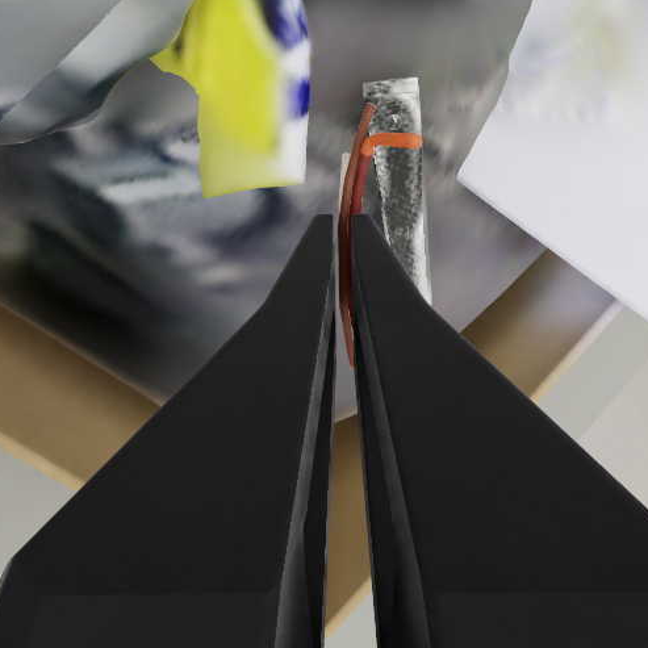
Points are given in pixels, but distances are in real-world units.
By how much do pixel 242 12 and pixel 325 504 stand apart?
0.09 m

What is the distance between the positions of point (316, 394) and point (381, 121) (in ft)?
0.27

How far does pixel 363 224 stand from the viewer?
0.355 feet

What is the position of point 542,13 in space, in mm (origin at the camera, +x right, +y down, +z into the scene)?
(49, -69, 145)

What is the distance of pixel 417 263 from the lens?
6.10 inches

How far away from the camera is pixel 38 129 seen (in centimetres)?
11.1

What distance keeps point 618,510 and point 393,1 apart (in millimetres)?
118

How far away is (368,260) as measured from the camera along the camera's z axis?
0.10 m

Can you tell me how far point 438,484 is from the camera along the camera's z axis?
5.7cm

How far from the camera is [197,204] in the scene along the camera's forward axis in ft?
0.48

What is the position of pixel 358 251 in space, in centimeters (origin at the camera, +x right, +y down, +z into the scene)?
(0.5, -1.1, 9.8)

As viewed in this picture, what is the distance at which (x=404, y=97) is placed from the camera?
137 millimetres

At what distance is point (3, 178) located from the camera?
14.1 cm

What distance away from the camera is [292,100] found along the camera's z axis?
141 mm

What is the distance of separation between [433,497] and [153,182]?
0.353ft

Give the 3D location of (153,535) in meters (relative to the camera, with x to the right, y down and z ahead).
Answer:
(-0.012, 0.014, 0.053)
